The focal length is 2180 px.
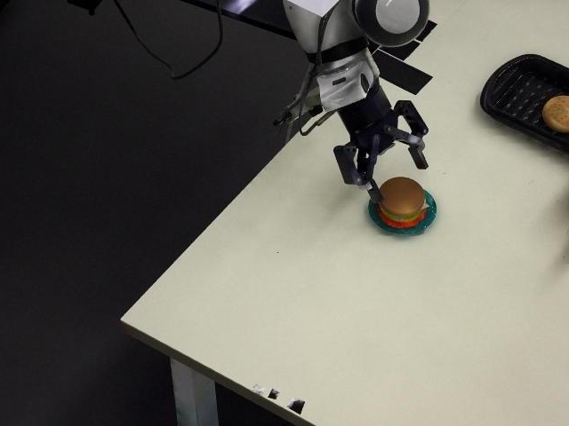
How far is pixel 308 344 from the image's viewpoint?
3.06 m

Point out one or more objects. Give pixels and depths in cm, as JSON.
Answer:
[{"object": "tomato slice", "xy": [414, 223], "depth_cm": 318.5}]

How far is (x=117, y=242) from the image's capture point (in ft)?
13.87

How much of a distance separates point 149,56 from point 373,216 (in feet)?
4.81

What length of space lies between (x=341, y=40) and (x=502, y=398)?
1.799 feet

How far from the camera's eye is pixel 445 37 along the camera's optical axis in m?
3.47

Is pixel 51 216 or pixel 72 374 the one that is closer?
pixel 72 374

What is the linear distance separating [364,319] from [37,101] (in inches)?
61.99

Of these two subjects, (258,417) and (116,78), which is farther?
(116,78)

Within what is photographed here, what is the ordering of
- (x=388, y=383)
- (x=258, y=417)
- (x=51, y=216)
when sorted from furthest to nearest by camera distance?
(x=51, y=216)
(x=258, y=417)
(x=388, y=383)

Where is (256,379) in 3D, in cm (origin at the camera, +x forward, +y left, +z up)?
(302.3, 3.9, -23.1)

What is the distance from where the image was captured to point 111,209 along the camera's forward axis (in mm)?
4285

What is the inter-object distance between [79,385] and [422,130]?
1.09 metres

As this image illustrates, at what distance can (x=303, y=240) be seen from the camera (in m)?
3.19

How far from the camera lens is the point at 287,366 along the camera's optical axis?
303.6 cm

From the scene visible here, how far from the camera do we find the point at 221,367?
3.04 metres

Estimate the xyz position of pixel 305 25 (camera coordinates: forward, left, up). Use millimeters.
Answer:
(3053, -29, 263)

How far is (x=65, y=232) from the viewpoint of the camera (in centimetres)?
424.9
